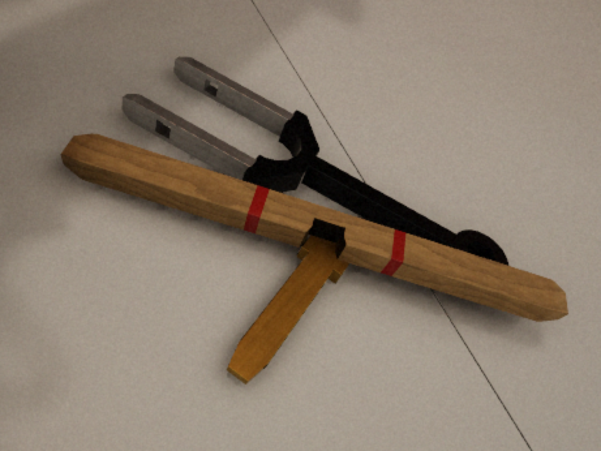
<question>Determine whether the wooden peg seen at (314, 254) is positioned farther from the camera than pixel (137, 312). True or false?</question>
<answer>true</answer>
<question>Determine whether pixel (591, 301) is positioned farther from the camera than the bar seen at (154, 170). True or false?</question>
<answer>true</answer>
<question>Determine whether pixel (301, 121) is positioned farther from the camera than pixel (222, 385). True or false?</question>
<answer>true</answer>
<question>Determine whether pixel (125, 308) is positioned farther from the camera than pixel (477, 138). True or false?</question>
<answer>false</answer>
<question>Straight-line distance, the wooden peg seen at (314, 254) to the bar seen at (154, 170)? Answer in a sentence.</question>
<answer>The distance is about 5.7 cm.</answer>
<question>What's the depth to pixel (329, 103)? Answer in a sentence.</question>
<answer>The depth is 22.0 cm.</answer>
<question>Determine the distance from pixel (329, 103) to pixel (477, 138). Answer in a sentence.</question>
<answer>I'd say 8.1 cm.</answer>
<question>Let me check the distance from pixel (137, 312) to pixel (125, 308). Tell me briefly.</question>
<answer>About 0.3 cm apart.</answer>
